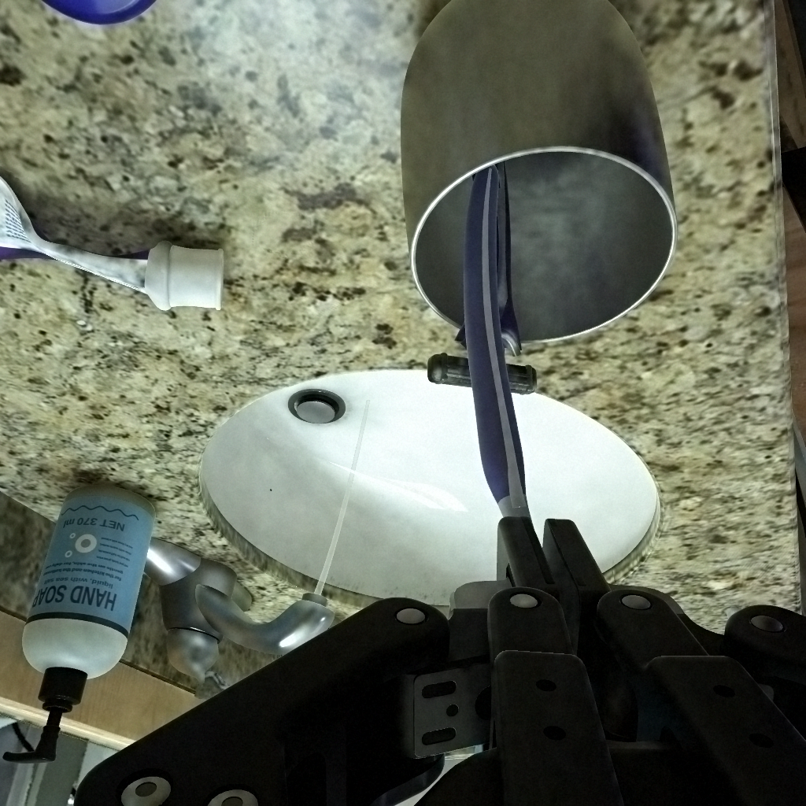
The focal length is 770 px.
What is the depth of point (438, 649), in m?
0.115
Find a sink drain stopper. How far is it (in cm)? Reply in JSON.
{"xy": [314, 405], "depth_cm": 73.5}
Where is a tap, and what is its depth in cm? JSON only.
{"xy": [200, 583], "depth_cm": 66.0}
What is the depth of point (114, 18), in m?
0.161
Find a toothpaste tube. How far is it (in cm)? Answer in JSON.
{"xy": [129, 266], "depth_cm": 34.5}
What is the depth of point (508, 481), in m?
0.179
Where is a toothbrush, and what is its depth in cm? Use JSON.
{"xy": [493, 393], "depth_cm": 19.1}
